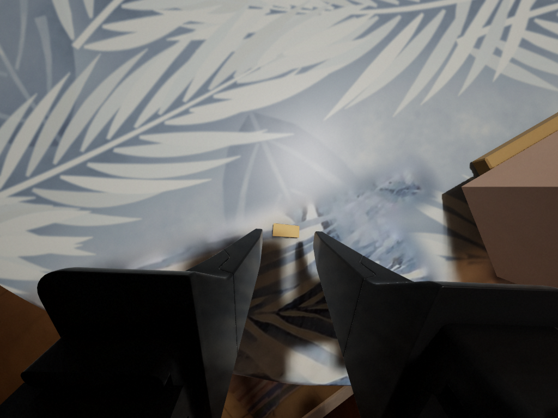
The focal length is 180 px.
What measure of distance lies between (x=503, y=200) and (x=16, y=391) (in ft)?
0.67

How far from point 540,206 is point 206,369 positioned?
0.564ft

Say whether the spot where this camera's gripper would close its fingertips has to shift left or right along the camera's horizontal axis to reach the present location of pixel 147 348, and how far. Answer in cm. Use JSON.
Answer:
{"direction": "left", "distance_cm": 3.0}

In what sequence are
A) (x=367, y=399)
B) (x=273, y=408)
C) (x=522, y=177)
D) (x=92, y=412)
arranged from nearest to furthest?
(x=92, y=412), (x=367, y=399), (x=522, y=177), (x=273, y=408)

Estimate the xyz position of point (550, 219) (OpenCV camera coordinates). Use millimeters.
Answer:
(145, 6, 97)

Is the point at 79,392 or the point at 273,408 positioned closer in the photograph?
the point at 79,392

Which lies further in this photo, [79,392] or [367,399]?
[367,399]

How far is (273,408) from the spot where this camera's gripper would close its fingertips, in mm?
1221

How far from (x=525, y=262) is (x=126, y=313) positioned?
0.689 ft

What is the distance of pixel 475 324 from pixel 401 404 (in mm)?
30

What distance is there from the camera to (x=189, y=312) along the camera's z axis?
1.39 inches

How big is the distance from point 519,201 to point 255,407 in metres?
1.26

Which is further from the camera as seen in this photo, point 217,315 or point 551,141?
point 551,141

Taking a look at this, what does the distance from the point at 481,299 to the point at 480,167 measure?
0.17 meters

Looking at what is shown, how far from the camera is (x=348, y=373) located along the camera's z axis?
65mm

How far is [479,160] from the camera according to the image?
139 millimetres

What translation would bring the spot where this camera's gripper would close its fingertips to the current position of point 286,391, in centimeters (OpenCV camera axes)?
(3.0, 86.8, 77.3)

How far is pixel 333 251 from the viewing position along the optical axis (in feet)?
0.25

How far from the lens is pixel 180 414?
0.110ft

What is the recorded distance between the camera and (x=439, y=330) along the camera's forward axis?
0.120 feet

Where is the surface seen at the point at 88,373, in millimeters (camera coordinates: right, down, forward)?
(-32, 28, 31)

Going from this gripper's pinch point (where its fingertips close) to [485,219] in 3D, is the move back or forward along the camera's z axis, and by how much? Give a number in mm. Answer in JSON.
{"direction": "forward", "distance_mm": 20}

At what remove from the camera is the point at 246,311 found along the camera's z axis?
7.6 centimetres

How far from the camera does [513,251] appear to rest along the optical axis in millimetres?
122

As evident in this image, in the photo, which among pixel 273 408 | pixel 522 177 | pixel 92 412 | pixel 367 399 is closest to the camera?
pixel 92 412

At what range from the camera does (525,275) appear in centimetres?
12.4

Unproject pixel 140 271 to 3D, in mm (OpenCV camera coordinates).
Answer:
(-25, 11, 33)
